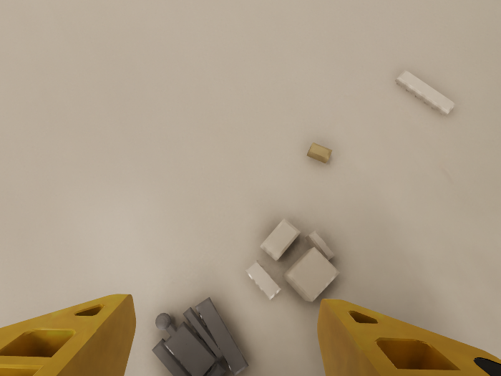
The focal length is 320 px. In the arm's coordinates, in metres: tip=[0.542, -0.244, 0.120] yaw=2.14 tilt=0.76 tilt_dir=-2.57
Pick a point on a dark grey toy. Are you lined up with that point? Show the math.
Dark grey toy: pixel (201, 357)
Spot straight below the gripper: (228, 300)
Gap right in the image ≈ -0.011 m
Gap up in the image ≈ -0.024 m
Image right, in the arm's axes = (cos(yaw), sin(yaw)) = (cos(2.14), sin(2.14)) = (-0.539, 0.842)
Image up, in the arm's axes = (-sin(yaw), cos(yaw)) = (-0.842, -0.539)
Move = gap right × image right + gap up × image up = -0.011 × (-0.539, 0.842) + (-0.024) × (-0.842, -0.539) = (0.026, 0.004) m
Target = tip + move = (0.542, -0.244) + (0.026, 0.004) = (0.568, -0.240) m
Distance to move = √(0.026² + 0.004²) = 0.026 m
Lined up (within 0.02 m)? 0.026 ≥ 0.02, so no
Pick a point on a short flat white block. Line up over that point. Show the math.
Short flat white block: pixel (256, 267)
Spot straight below the gripper: (228, 300)
Gap right in the image ≈ 0.014 m
Gap up in the image ≈ 0.016 m
Image right, in the arm's axes = (cos(yaw), sin(yaw)) = (cos(2.14), sin(2.14)) = (-0.539, 0.842)
Image up, in the arm's axes = (-sin(yaw), cos(yaw)) = (-0.842, -0.539)
Move = gap right × image right + gap up × image up = 0.014 × (-0.539, 0.842) + 0.016 × (-0.842, -0.539) = (-0.021, 0.003) m
Target = tip + move = (0.542, -0.244) + (-0.021, 0.003) = (0.521, -0.241) m
Distance to move = √((-0.021)² + 0.003²) = 0.021 m
Lined up already (within 0.02 m)? 0.021 ≥ 0.02, so no
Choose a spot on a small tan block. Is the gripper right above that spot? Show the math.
Small tan block: pixel (322, 155)
Spot straight below the gripper: (228, 300)
Gap right in the image ≈ 0.049 m
Gap up in the image ≈ 0.073 m
Image right, in the arm's axes = (cos(yaw), sin(yaw)) = (cos(2.14), sin(2.14)) = (-0.539, 0.842)
Image up, in the arm's axes = (-sin(yaw), cos(yaw)) = (-0.842, -0.539)
Move = gap right × image right + gap up × image up = 0.049 × (-0.539, 0.842) + 0.073 × (-0.842, -0.539) = (-0.088, 0.002) m
Target = tip + move = (0.542, -0.244) + (-0.088, 0.002) = (0.454, -0.242) m
Distance to move = √((-0.088)² + 0.002²) = 0.088 m
Lined up (within 0.02 m)? 0.088 ≥ 0.02, so no
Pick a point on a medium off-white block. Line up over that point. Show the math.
Medium off-white block: pixel (283, 232)
Spot straight below the gripper: (228, 300)
Gap right in the image ≈ 0.026 m
Gap up in the image ≈ 0.032 m
Image right, in the arm's axes = (cos(yaw), sin(yaw)) = (cos(2.14), sin(2.14)) = (-0.539, 0.842)
Image up, in the arm's axes = (-sin(yaw), cos(yaw)) = (-0.842, -0.539)
Move = gap right × image right + gap up × image up = 0.026 × (-0.539, 0.842) + 0.032 × (-0.842, -0.539) = (-0.041, 0.005) m
Target = tip + move = (0.542, -0.244) + (-0.041, 0.005) = (0.501, -0.239) m
Distance to move = √((-0.041)² + 0.005²) = 0.041 m
Lined up already (within 0.02 m)? 0.041 ≥ 0.02, so no
